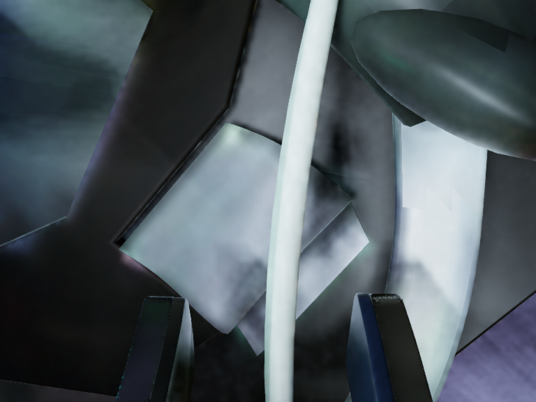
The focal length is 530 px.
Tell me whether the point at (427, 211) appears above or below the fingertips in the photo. above
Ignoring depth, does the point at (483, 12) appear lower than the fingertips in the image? no
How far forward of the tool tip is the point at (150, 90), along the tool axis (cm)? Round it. 4
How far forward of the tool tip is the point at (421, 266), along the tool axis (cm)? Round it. 2
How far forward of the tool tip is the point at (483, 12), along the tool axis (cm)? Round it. 1
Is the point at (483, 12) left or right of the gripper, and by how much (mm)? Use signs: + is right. 28
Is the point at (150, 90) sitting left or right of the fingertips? left
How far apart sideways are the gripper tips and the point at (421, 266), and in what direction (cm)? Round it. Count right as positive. 3
